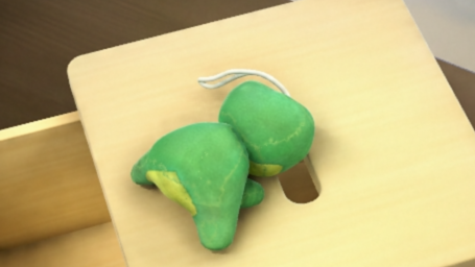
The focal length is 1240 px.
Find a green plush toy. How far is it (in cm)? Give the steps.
Pixel: (206, 187)
Opposite edges: (178, 204), (281, 83)
Size in the image = √((281 - 178)² + (204 - 83)²) = 159 px
Actual size ≈ 6.4 cm
Depth = focal length · actual size / size in the image = 1240 · 6.4 / 159 = 49.9 cm
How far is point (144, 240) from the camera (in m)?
0.48
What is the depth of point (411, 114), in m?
0.51
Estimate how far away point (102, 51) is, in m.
0.53
